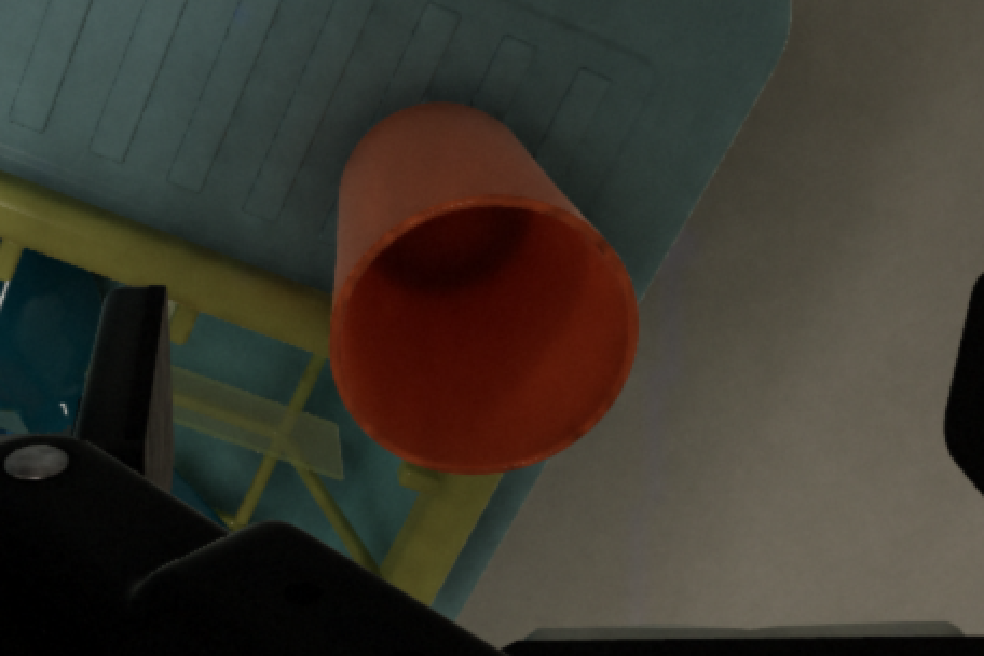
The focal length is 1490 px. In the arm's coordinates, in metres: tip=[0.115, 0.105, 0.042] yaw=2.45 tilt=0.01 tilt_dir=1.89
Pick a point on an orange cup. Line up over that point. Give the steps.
Orange cup: at (462, 354)
Going straight down, the gripper lands at: (465, 122)
Gap right in the image ~ -0.002 m
Gap up in the image ~ -0.031 m
Image right, in the arm's axes = (cos(yaw), sin(yaw)) = (cos(2.45), sin(2.45)) = (-0.770, 0.638)
Image up, in the arm's axes = (-sin(yaw), cos(yaw)) = (-0.638, -0.770)
Move = gap right * image right + gap up * image up = -0.002 * (-0.770, 0.638) + (-0.031) * (-0.638, -0.770) = (0.021, 0.023) m
New position = tip + move = (0.115, 0.105) + (0.021, 0.023) = (0.136, 0.128) m
Length of the move = sqrt(0.021**2 + 0.023**2) = 0.031 m
Already lined up (within 0.02 m)? 0.031 >= 0.02, so no
